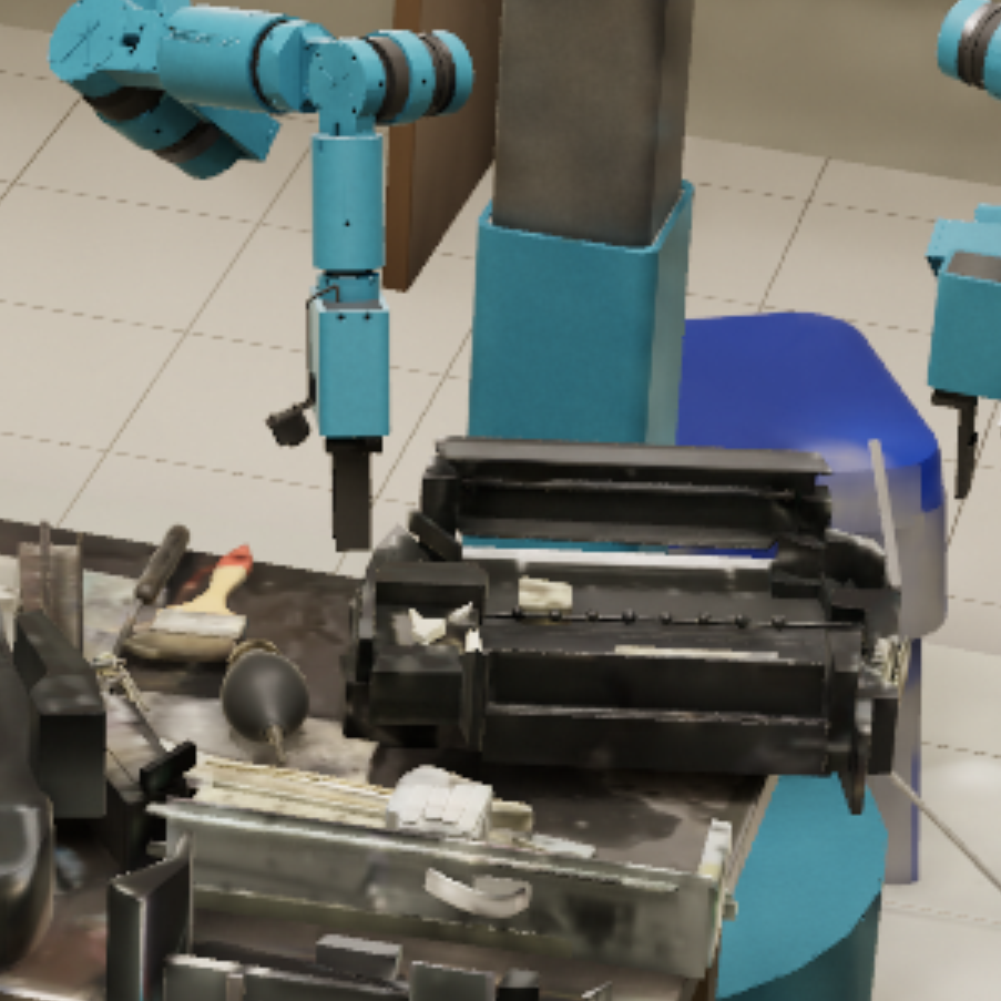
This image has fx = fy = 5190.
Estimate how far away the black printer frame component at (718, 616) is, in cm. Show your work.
Actual size: about 37.9 cm
Edge pixels: (365, 567), (911, 643)
Size in pixels = sqrt((911 - 365)^2 + (643 - 567)^2) = 551 px
Distance from the camera = focal length * actual size / size in pixels = 5190 * 37.9 / 551 = 357.0 cm
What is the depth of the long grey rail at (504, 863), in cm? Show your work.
Actual size: about 37.4 cm
Edge pixels: (143, 813), (730, 895)
Size in pixels = sqrt((730 - 143)^2 + (895 - 813)^2) = 593 px
Distance from the camera = focal length * actual size / size in pixels = 5190 * 37.4 / 593 = 327.3 cm
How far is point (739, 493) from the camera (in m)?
3.642
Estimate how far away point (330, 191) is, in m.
3.408
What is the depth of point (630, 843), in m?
3.400
